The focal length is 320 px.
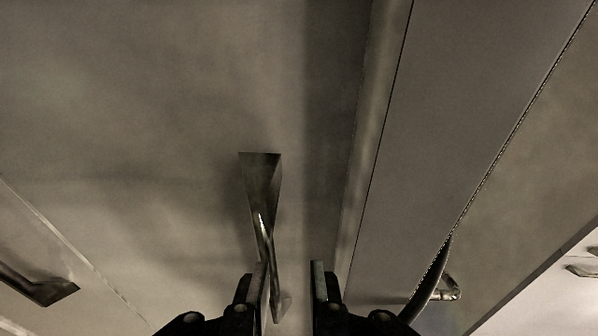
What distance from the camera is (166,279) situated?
10.37 inches

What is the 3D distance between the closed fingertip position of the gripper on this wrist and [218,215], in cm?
5.5

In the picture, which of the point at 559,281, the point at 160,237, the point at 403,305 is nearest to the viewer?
the point at 403,305

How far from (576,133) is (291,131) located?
2.675ft

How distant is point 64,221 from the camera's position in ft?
0.687

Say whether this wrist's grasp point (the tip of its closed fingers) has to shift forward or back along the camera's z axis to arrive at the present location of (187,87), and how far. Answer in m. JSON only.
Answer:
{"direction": "back", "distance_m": 0.047}

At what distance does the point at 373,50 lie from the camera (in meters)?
0.124

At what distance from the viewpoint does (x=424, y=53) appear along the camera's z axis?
0.080 m

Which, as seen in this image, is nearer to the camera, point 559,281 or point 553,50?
point 553,50

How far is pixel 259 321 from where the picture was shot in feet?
0.454

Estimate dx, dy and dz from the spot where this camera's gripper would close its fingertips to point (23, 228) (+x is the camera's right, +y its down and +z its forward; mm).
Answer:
(-181, -18, 42)

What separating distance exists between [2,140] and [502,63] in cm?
21.3

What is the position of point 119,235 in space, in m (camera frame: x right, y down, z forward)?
(-0.122, 0.046, 0.217)

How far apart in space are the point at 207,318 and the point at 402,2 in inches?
13.17

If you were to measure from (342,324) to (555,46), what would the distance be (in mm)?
108

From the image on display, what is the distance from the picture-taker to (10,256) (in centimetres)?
25.0

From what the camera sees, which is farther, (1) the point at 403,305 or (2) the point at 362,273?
(1) the point at 403,305

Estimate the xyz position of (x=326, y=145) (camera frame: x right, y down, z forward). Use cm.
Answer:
(1.2, -1.0, 14.5)

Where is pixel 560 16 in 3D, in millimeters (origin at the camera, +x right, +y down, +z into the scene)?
(58, -34, 71)

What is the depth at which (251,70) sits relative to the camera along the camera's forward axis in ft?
0.396

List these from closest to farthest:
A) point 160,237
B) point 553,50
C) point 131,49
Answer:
point 553,50, point 131,49, point 160,237

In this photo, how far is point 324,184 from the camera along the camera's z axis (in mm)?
164

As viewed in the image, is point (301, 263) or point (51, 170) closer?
point (51, 170)

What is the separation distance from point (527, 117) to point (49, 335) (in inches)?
42.87

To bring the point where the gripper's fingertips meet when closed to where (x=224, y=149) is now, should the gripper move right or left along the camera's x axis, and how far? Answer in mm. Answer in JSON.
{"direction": "left", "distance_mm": 30}

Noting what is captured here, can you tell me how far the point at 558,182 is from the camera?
73.5 cm

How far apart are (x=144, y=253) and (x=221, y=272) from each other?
0.058 metres
